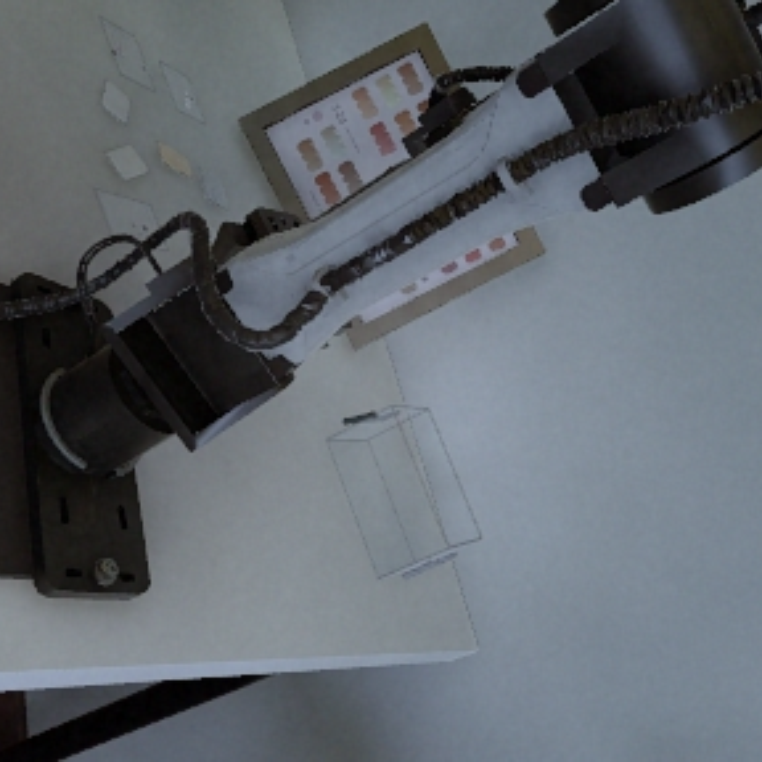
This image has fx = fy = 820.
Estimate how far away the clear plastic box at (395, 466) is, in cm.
70.8
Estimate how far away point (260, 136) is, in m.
0.872
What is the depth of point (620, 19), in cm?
29.1
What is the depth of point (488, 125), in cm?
33.0
